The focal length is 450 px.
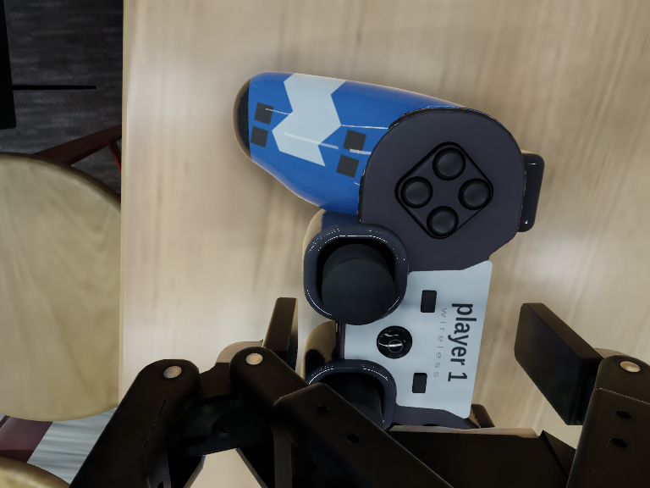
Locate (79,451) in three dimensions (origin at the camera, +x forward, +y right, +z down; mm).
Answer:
(1390, -753, 638)

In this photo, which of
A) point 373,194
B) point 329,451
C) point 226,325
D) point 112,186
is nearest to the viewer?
point 329,451

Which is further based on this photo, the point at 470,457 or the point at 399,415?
the point at 399,415

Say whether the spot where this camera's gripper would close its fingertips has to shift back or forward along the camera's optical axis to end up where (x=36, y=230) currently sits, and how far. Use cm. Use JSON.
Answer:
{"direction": "forward", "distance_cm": 32.1}

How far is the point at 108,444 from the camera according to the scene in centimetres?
8.2

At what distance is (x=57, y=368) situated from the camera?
1.784 ft

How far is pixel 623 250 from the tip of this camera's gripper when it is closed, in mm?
88

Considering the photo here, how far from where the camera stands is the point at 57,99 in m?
1.068

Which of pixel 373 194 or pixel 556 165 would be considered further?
pixel 556 165

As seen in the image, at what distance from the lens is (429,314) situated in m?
0.135

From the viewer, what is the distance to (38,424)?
73.0cm

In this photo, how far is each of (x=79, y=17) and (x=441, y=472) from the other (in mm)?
1223

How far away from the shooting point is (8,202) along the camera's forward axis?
0.478 metres

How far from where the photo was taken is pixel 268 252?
0.172m

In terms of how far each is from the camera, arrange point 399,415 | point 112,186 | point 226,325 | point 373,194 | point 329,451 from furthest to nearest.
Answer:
1. point 112,186
2. point 226,325
3. point 399,415
4. point 373,194
5. point 329,451

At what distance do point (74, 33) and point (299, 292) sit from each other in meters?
1.127

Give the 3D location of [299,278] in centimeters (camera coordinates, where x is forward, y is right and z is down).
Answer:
(17.6, -1.0, 1.3)

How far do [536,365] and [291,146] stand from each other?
0.103m

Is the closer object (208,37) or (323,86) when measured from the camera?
(323,86)

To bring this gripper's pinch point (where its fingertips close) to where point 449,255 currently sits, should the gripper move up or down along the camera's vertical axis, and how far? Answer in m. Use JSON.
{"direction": "up", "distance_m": 0.021}

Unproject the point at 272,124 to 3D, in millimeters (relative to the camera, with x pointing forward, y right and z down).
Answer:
(132, -15, -35)

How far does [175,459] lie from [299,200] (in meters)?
0.093

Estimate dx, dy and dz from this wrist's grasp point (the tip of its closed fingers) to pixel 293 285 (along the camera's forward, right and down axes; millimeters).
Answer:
(9, -41, -8)

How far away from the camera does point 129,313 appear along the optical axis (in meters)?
0.180

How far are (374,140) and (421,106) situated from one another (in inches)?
0.65

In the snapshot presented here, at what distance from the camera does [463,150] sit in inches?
4.72

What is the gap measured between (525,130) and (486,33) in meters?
0.036
